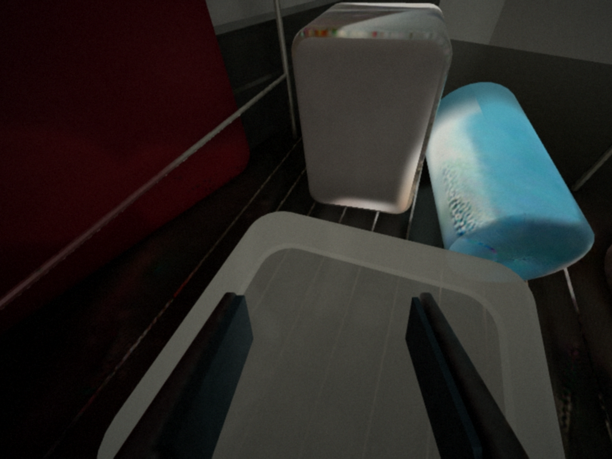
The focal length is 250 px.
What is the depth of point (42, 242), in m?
0.17
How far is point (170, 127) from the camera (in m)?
0.20
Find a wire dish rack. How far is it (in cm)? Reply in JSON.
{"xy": [29, 281], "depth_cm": 11.4}
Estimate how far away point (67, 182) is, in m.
0.17
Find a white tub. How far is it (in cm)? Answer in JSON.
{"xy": [374, 93], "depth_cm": 15.1}
